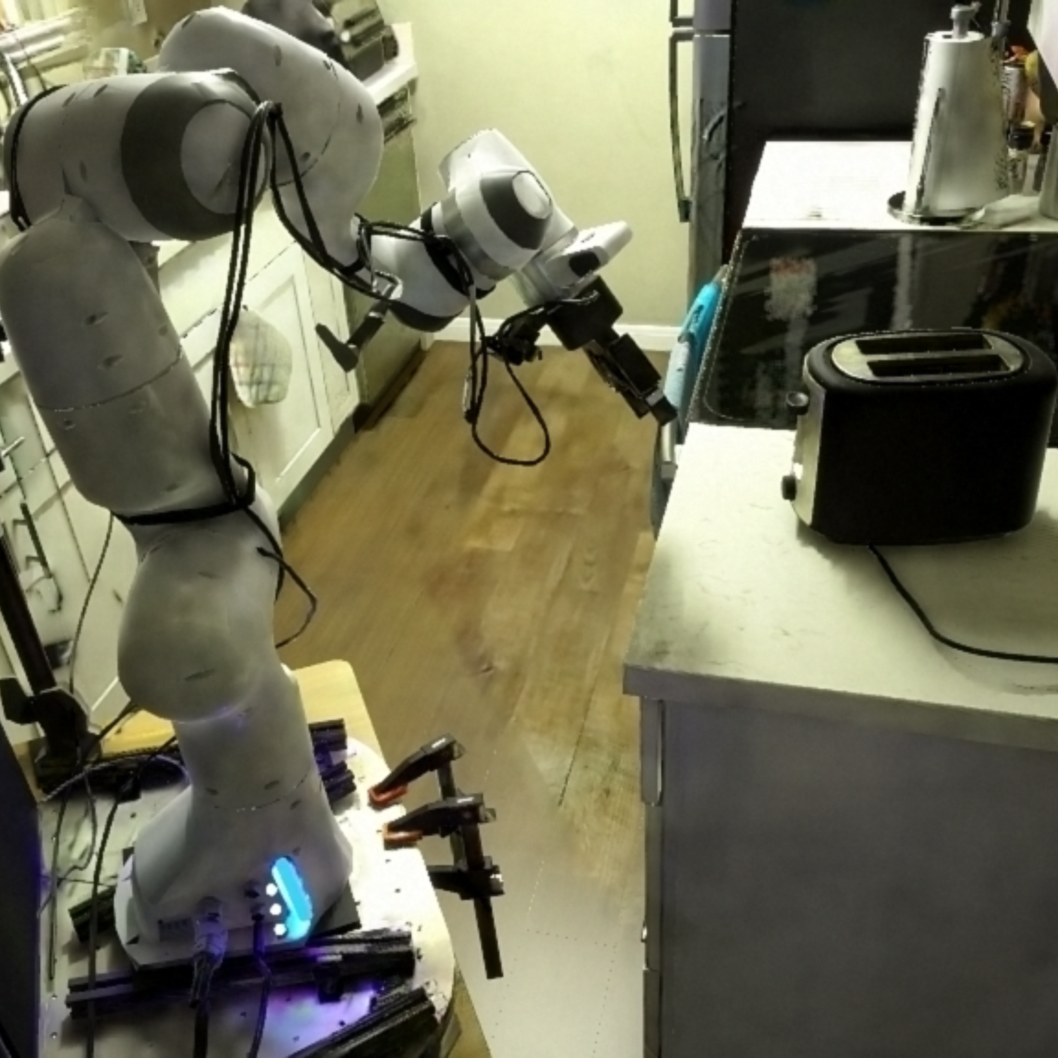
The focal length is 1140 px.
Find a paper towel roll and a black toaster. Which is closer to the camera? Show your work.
Paper towel roll: at (976, 138), depth ≈ 194.8 cm
Black toaster: at (937, 401), depth ≈ 111.3 cm
Depths: 111.3 < 194.8
Answer: black toaster
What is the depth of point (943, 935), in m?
1.221
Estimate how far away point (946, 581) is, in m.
1.169
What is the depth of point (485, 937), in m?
1.233
